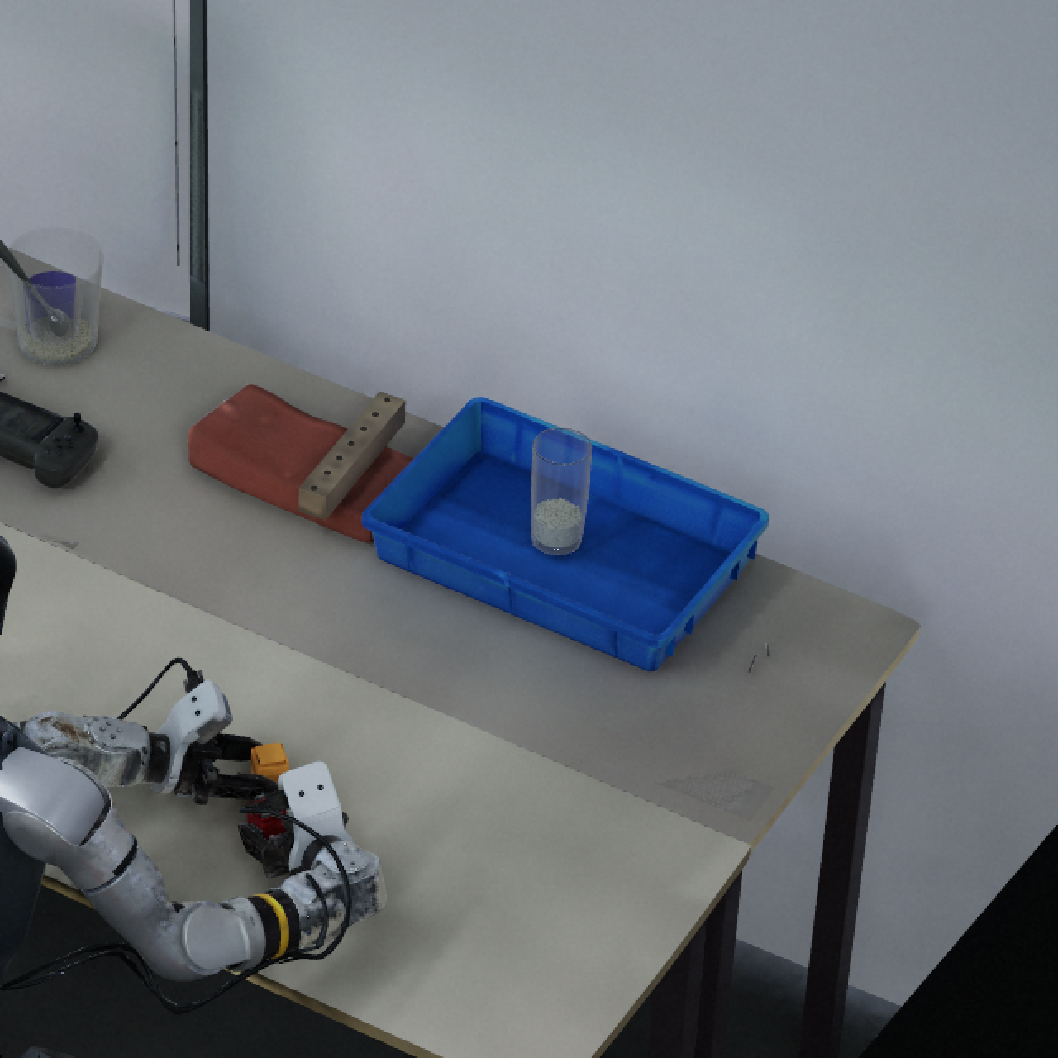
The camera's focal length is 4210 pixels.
[request] What's the length of the vector from the blue plastic bin at pixel (462,526) to the dark gray game controller at pixel (35,435)?
[A] 0.47 m [B] 0.28 m
[reply] A
[request] Give me a length estimate for the clear tall glass at pixel (559,511).
[A] 0.14 m [B] 0.22 m
[reply] A
[request] Before the grasp: does the clear tall glass at pixel (559,511) fit within a 0.034 m grip aperture?
[A] No [B] Yes
[reply] A
[request] How far away does the tan block at pixel (334,485) sit from the point where this was shot?
[A] 2.14 m [B] 4.38 m [C] 8.98 m
[reply] B
